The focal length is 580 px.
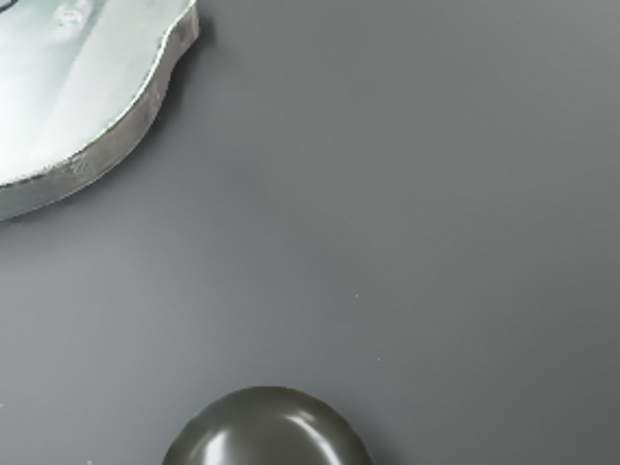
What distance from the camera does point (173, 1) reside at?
0.814 ft

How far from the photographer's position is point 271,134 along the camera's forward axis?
23.7cm

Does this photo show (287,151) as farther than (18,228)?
Yes

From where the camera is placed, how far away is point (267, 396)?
0.438 ft

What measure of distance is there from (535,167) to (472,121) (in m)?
0.031

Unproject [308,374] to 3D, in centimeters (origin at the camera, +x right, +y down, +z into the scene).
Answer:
(-0.1, 4.4, 18.6)

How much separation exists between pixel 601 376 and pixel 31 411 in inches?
6.86

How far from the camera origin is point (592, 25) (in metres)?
0.280

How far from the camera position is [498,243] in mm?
214

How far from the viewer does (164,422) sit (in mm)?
176

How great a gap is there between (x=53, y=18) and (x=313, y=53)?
11.6 cm

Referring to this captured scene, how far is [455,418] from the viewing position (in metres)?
0.182

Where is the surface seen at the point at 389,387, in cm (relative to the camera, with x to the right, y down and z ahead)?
(2.3, 4.7, 18.5)

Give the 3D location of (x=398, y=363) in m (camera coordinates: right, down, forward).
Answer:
(0.027, 0.040, 0.189)

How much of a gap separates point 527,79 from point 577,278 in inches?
3.78

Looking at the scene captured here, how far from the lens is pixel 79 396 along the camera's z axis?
0.178 m

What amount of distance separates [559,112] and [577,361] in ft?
0.354

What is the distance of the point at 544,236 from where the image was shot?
0.217 metres

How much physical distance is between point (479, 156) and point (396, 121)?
0.117 ft
